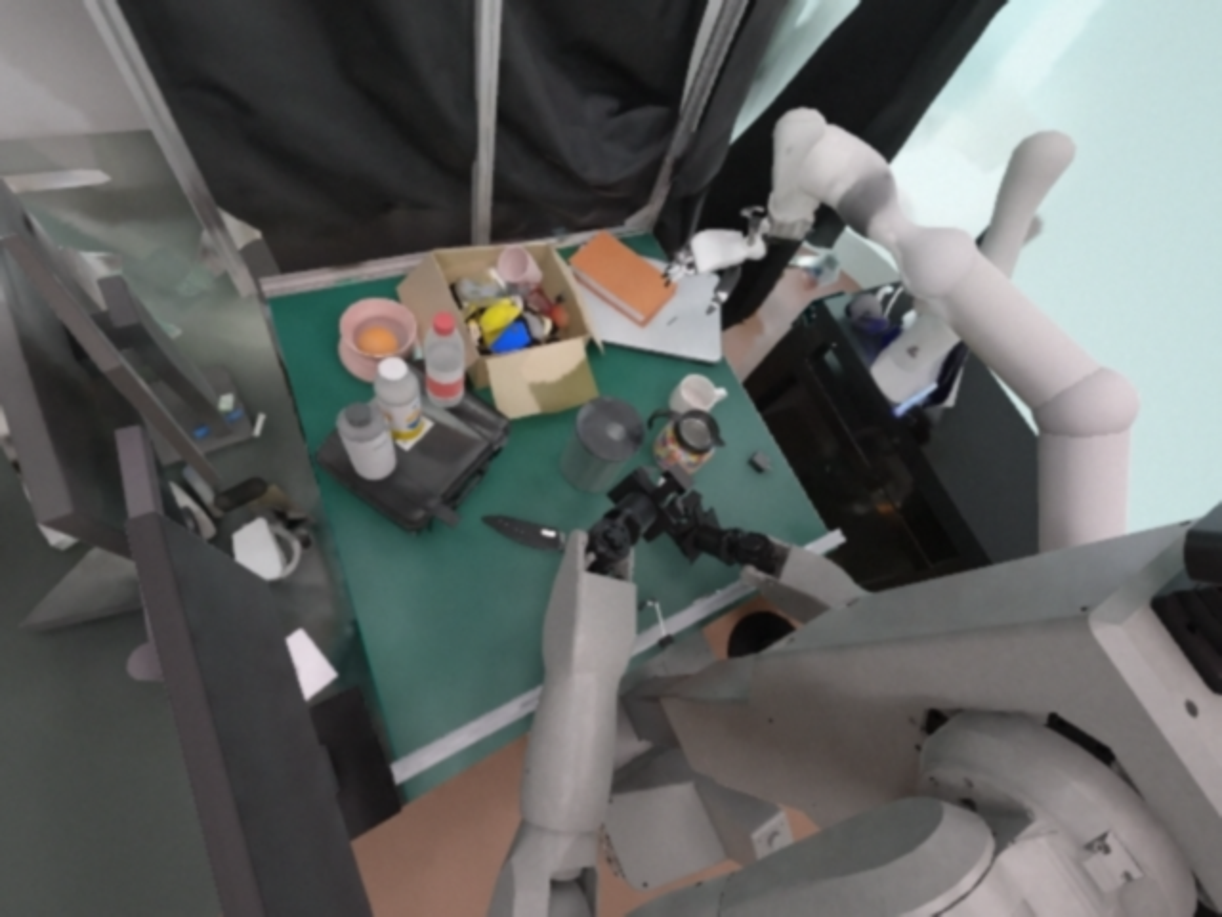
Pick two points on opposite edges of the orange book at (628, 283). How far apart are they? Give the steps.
Actual size ≈ 24.7 cm
Edge pixels: (580, 248), (662, 307)
Size in the image = √((662 − 580)² + (307 − 248)²) = 101 px
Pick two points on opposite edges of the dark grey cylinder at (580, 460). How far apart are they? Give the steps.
Actual size ≈ 12.6 cm
Edge pixels: (561, 450), (614, 479)
Size in the image = √((614 − 561)² + (479 − 450)²) = 60 px
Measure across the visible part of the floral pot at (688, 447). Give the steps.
Actual size ≈ 14.4 cm
Edge pixels: (655, 441), (723, 441)
Size in the image = 723 − 655 = 68 px
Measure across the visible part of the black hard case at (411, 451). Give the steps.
Actual size ≈ 21.4 cm
Edge pixels: (371, 508), (444, 407)
Size in the image = √((444 − 371)² + (508 − 407)²) = 125 px
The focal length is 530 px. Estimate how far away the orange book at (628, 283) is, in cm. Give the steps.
Depth = focal length × actual size ÷ size in the image = 530 × 24.7 ÷ 101 = 129.6 cm
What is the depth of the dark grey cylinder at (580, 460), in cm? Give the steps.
Depth = focal length × actual size ÷ size in the image = 530 × 12.6 ÷ 60 = 111.3 cm
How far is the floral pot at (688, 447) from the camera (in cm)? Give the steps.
Depth = focal length × actual size ÷ size in the image = 530 × 14.4 ÷ 68 = 112.2 cm
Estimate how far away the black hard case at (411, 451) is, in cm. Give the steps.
Depth = focal length × actual size ÷ size in the image = 530 × 21.4 ÷ 125 = 90.7 cm
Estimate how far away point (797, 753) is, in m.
0.664
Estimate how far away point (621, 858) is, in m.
1.192
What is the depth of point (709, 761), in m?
0.928
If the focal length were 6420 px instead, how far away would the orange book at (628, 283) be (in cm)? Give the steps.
Depth = focal length × actual size ÷ size in the image = 6420 × 24.7 ÷ 101 = 1570.0 cm
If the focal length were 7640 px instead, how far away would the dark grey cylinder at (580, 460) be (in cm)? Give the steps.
Depth = focal length × actual size ÷ size in the image = 7640 × 12.6 ÷ 60 = 1604.4 cm
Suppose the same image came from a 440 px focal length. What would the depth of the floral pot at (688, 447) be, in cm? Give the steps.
Depth = focal length × actual size ÷ size in the image = 440 × 14.4 ÷ 68 = 93.2 cm
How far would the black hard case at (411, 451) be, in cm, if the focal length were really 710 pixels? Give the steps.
Depth = focal length × actual size ÷ size in the image = 710 × 21.4 ÷ 125 = 121.6 cm
